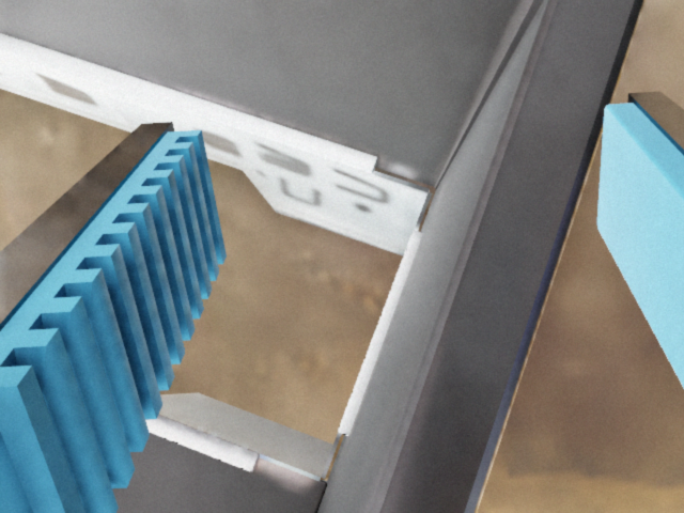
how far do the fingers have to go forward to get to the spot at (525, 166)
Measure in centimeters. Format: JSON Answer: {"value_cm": 2.3}
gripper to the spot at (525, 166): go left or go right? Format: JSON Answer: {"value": "right"}
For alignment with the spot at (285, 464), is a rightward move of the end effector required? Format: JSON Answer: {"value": false}
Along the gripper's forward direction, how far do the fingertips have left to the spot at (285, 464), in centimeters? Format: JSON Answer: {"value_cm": 1.1}
